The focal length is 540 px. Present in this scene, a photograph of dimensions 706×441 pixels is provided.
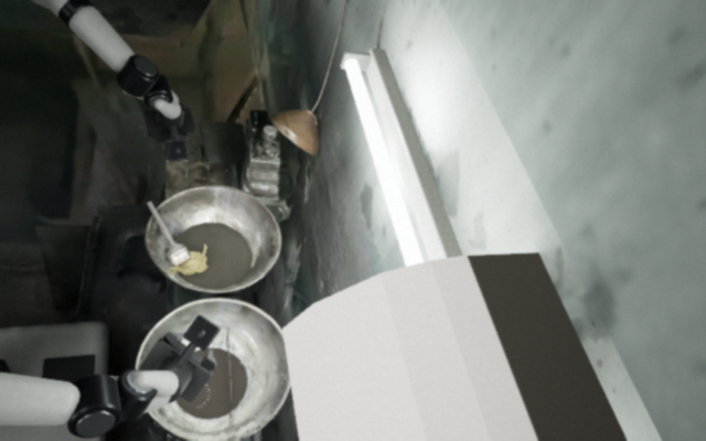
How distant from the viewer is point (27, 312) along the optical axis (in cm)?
201.2

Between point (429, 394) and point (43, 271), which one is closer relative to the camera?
point (429, 394)

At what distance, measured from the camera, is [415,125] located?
899 mm

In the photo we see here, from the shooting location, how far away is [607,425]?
503 mm

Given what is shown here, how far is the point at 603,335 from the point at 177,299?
39.38 inches

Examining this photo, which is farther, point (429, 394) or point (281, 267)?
point (281, 267)

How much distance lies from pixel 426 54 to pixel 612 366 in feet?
1.794

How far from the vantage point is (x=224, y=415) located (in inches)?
44.22

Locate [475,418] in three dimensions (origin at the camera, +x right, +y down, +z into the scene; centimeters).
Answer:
(11.0, 17.7, 48.2)

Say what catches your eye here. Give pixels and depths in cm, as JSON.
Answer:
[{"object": "metal basin", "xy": [224, 230], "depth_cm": 139.0}, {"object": "yellow bristled brush", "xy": [179, 259], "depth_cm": 127.7}, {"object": "brown lamp shade", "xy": [291, 126], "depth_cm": 133.7}]

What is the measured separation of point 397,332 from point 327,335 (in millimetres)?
82

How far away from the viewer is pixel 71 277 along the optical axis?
6.186ft

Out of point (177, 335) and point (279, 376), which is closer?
point (177, 335)

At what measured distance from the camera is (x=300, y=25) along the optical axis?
62.68 inches

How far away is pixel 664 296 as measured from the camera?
1.513ft

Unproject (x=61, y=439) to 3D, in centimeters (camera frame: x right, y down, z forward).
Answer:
(-88.4, 66.4, 163.2)

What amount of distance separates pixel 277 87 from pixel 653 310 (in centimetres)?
162.5

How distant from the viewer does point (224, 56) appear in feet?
8.172
